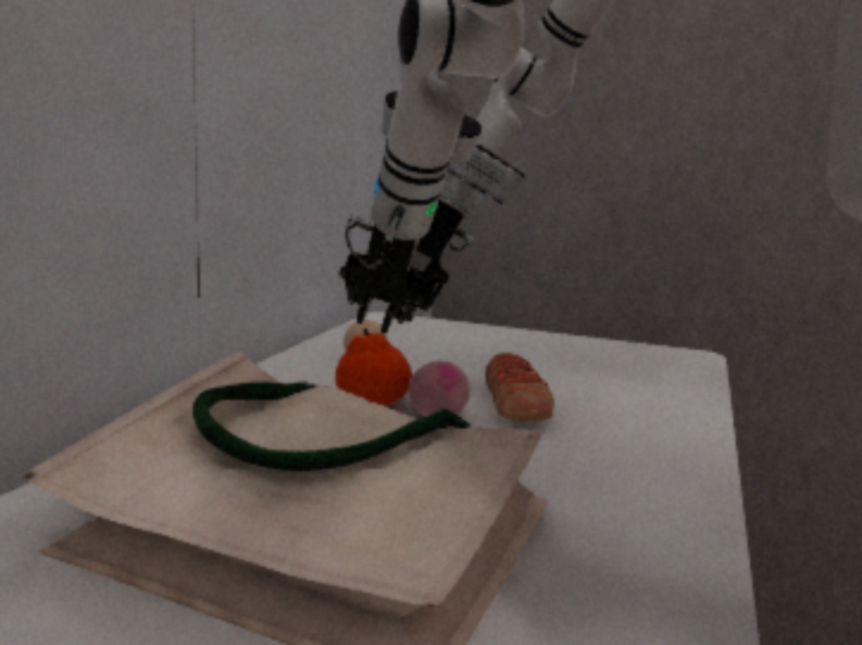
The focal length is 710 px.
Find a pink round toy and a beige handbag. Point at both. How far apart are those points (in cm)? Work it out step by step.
Pink round toy: pixel (441, 389), depth ≈ 75.8 cm
Beige handbag: pixel (410, 512), depth ≈ 48.2 cm
Offset across the image ≈ 3.9 cm
Depth offset = 75.8 − 48.2 = 27.6 cm
Total distance = √(offset across the image² + depth offset²) = √(3.9² + 27.6²) = 27.9 cm
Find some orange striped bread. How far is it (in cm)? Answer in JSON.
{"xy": [513, 379], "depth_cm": 80.1}
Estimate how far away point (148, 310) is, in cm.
77.2
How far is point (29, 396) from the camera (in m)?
0.642
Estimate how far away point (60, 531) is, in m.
0.536
